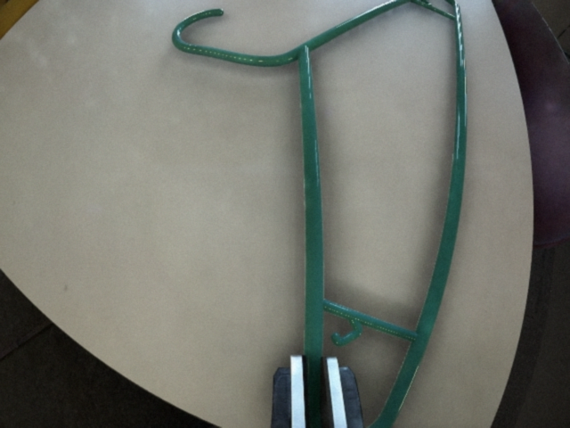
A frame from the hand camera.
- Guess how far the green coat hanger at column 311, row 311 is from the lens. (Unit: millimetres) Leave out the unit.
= 113
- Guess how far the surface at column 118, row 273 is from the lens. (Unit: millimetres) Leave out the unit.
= 134
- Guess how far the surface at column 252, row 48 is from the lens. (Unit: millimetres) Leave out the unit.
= 185
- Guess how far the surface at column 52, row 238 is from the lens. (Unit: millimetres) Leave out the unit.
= 139
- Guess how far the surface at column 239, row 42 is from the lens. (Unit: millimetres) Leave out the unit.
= 188
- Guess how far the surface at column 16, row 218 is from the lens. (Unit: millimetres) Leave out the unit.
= 142
